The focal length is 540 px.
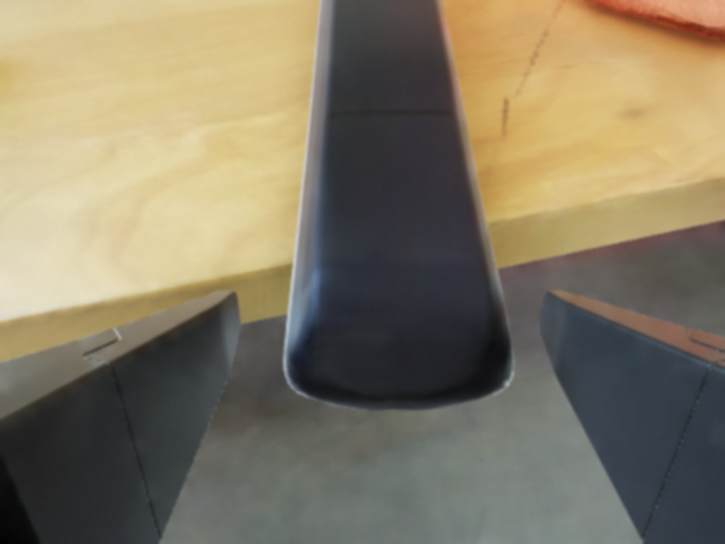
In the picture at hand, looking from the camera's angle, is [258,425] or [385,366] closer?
[385,366]

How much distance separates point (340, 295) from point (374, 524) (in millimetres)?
251

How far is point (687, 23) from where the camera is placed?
0.696 ft

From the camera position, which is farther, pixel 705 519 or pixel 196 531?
pixel 196 531

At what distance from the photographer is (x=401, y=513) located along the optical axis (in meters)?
0.319

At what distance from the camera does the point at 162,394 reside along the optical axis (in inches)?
3.48

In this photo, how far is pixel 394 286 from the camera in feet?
0.354

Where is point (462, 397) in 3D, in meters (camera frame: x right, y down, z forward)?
(0.020, 0.025, 0.110)

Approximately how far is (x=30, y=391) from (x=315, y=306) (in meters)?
0.054

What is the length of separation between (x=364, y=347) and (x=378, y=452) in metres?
0.255

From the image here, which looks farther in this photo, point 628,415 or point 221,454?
point 221,454

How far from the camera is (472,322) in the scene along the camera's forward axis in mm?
107

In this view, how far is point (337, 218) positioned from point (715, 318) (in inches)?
15.53

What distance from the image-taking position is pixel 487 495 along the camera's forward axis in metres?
0.325

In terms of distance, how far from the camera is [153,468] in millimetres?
87

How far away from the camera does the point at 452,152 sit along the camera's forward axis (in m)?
0.133

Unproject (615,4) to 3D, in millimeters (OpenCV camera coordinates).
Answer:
(104, -110, 223)
